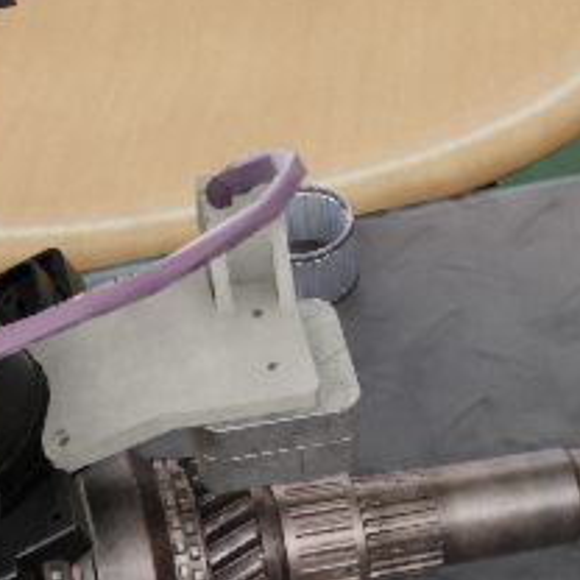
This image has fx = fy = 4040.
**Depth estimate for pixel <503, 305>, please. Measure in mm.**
1175 millimetres

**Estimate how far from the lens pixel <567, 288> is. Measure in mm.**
1177 millimetres

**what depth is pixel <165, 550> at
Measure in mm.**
1035 millimetres

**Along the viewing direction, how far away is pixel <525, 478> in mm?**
1070 millimetres

